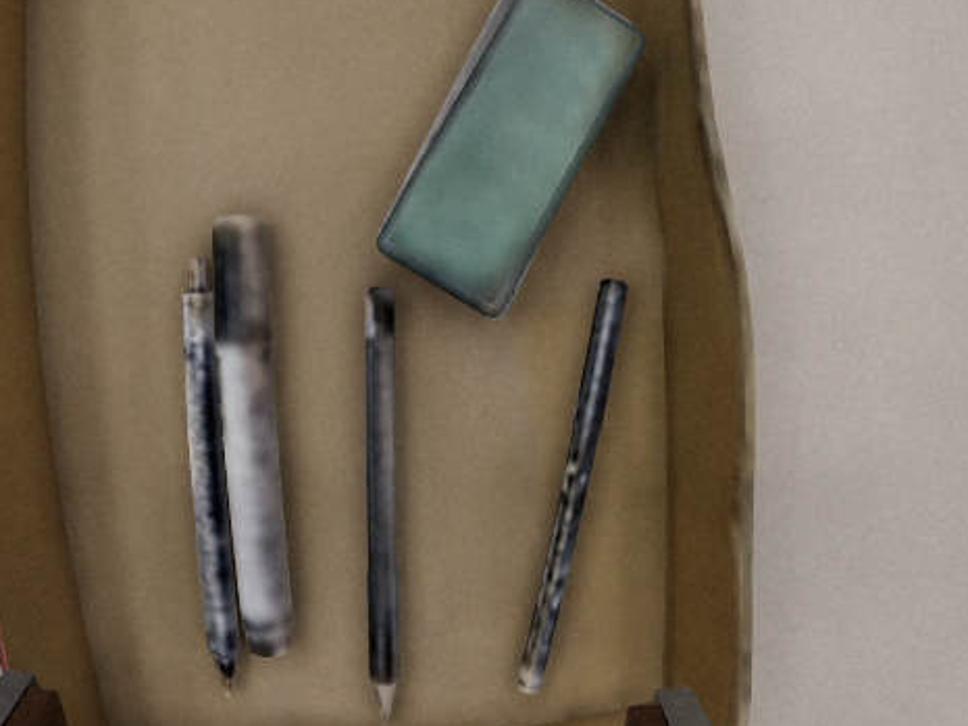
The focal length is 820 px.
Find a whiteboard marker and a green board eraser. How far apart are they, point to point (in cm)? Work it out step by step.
Whiteboard marker: at (255, 427), depth: about 25.7 cm
Green board eraser: at (475, 194), depth: about 23.3 cm
Gap across the image: about 9.8 cm
Depth gap = 25.7 - 23.3 = 2.4 cm
Straight-line distance = sqrt(gap across the image^2 + depth gap^2) = sqrt(9.8^2 + 2.4^2) = 10.1 cm
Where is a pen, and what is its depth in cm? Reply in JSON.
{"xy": [215, 566], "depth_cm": 26.9}
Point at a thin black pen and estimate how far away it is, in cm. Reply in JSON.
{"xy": [602, 323], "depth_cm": 26.0}
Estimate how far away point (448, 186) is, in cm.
23.2
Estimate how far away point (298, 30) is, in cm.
25.7
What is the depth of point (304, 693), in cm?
28.7
